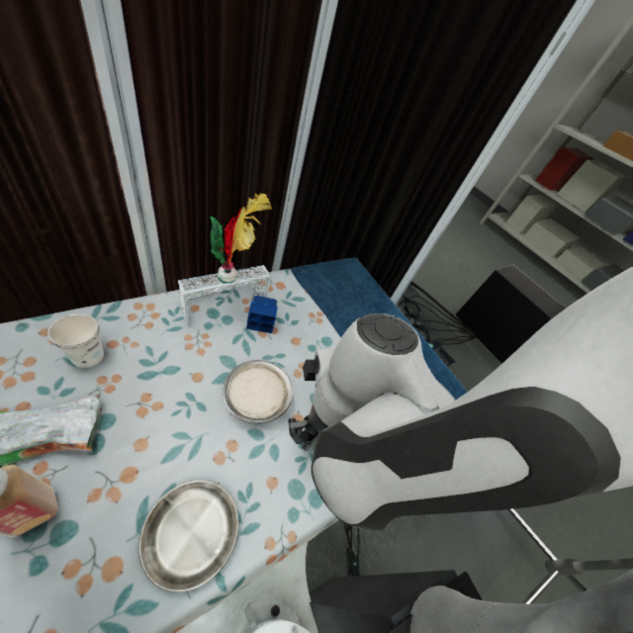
**Question:** How far does the silver metal plate at pixel <173, 521> lie from the point of view of this shot? Round it.
**Answer:** 48 cm

**Question:** Need depth of the brown drink bottle at pixel <34, 500> from the camera. Round it.
**Answer:** 39 cm

**Question:** What's the camera's distance to the blue compartmented box at pixel <262, 314>? Round it.
**Answer:** 71 cm

